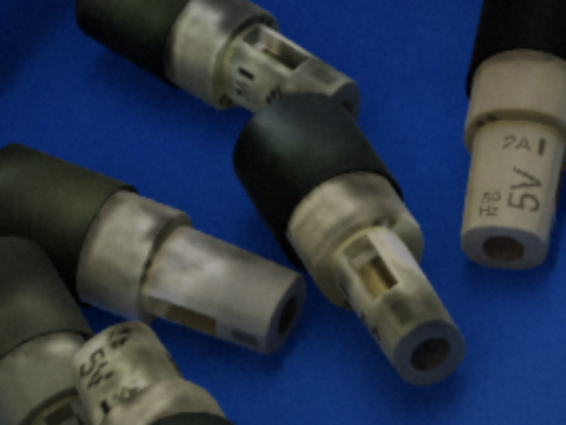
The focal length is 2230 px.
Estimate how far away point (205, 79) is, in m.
0.40
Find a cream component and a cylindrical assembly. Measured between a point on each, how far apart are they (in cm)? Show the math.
Cream component: at (518, 172), depth ~ 36.7 cm
Cylindrical assembly: at (347, 195), depth ~ 35.8 cm
Difference in the image plane ~ 2.9 cm
Depth difference = 36.7 - 35.8 = 0.9 cm
Straight-line distance = sqrt(difference in the image plane**2 + depth difference**2) = sqrt(2.9**2 + 0.9**2) = 3.0 cm
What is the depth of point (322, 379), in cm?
35.7
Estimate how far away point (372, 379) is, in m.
0.35
